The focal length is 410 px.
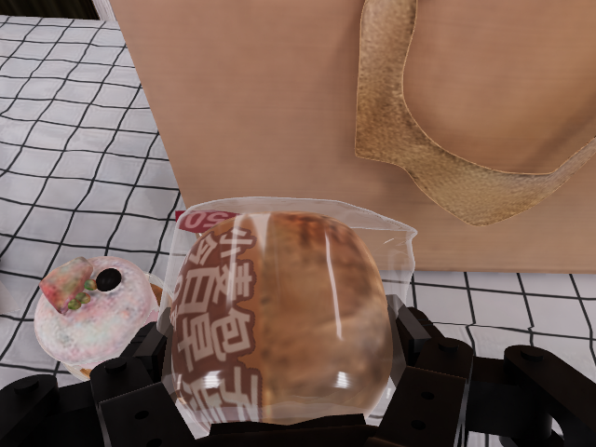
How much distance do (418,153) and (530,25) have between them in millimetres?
81

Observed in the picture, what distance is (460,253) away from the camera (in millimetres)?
351

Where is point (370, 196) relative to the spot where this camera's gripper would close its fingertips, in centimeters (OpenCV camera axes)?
(5.9, -5.7, 15.4)

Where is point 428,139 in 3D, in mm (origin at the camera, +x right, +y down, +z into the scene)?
(73, -47, 228)

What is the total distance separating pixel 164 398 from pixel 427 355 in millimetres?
63

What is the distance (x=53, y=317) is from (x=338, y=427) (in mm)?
222

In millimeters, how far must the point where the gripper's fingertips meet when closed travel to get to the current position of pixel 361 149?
140

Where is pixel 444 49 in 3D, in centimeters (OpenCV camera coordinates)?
(7.3, -8.7, 20.3)

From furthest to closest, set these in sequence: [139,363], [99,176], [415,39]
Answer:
1. [99,176]
2. [415,39]
3. [139,363]

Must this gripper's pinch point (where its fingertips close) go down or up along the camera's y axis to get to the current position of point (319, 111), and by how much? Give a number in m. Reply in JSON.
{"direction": "up", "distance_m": 0.106}

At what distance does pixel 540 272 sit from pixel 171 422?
383 millimetres

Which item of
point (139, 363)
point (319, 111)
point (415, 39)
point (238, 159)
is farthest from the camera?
point (238, 159)

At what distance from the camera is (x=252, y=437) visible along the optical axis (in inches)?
3.02

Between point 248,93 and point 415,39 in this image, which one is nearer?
point 415,39

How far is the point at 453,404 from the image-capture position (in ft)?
0.244

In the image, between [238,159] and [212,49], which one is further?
[238,159]

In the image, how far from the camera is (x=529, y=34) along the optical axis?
0.619 ft

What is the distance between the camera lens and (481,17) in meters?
0.185

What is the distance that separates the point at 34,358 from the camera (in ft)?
1.080

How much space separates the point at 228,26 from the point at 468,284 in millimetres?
292

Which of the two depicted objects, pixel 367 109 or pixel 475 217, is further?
pixel 475 217

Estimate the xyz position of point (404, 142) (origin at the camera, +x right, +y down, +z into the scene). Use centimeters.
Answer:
(6.2, -4.7, 23.7)

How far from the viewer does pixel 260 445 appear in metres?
0.074

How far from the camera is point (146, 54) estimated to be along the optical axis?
223mm

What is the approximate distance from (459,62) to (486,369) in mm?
163

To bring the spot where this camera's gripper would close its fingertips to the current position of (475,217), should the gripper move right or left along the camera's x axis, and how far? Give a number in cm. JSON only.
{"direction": "right", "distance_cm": 12.0}

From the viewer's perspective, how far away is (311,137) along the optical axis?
26.4 centimetres
